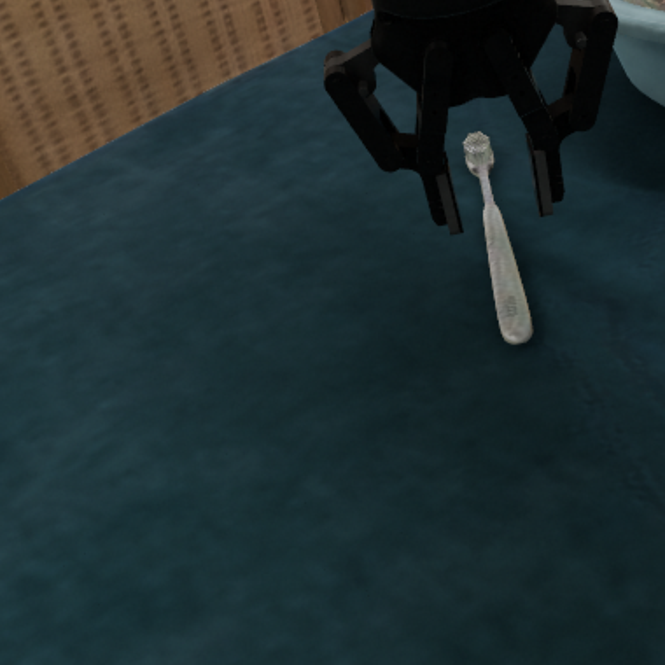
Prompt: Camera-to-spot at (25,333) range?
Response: 26.2 inches

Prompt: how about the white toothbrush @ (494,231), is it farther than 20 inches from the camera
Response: yes

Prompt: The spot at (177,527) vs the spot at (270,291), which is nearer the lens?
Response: the spot at (177,527)

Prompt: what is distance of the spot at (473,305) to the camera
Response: 23.3 inches

